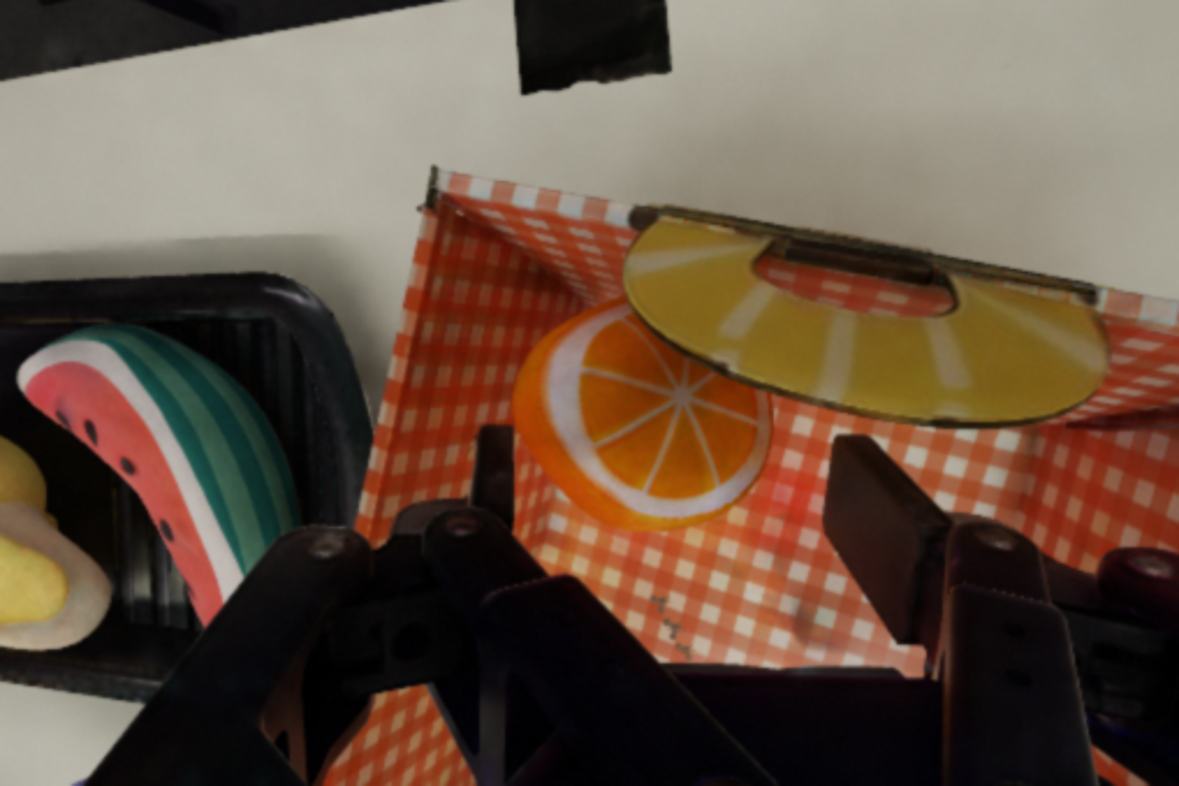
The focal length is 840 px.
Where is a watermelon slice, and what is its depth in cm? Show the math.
Position in the image: (188, 420)
Endpoints: (129, 482), (246, 392)
Size in the image = √((246 − 129)² + (482 − 392)²) = 148 px
Real size ≈ 4.8 cm
Depth = focal length × real size ÷ size in the image = 840 × 4.8 ÷ 148 = 27.2 cm
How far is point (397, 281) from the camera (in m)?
0.297
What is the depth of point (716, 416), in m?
0.183
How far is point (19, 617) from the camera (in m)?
0.282
